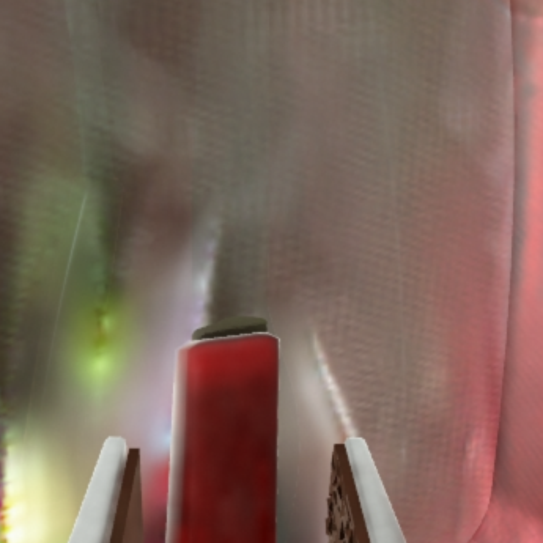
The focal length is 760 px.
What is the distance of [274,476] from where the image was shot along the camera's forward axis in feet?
0.49

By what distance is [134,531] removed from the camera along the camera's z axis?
137mm

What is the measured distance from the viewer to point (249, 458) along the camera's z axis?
147 millimetres

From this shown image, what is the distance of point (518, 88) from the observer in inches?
6.98

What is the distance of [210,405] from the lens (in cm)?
14.5

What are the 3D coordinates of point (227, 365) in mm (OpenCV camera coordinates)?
(-9, 18, 148)

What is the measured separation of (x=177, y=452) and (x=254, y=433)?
15mm

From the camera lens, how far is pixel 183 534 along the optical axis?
0.462ft

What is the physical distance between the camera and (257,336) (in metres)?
0.15

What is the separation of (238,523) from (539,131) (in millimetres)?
108

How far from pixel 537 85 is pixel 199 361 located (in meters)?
0.10

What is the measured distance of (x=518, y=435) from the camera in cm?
19.2

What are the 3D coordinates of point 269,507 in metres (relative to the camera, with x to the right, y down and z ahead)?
(0.000, 0.045, 0.147)
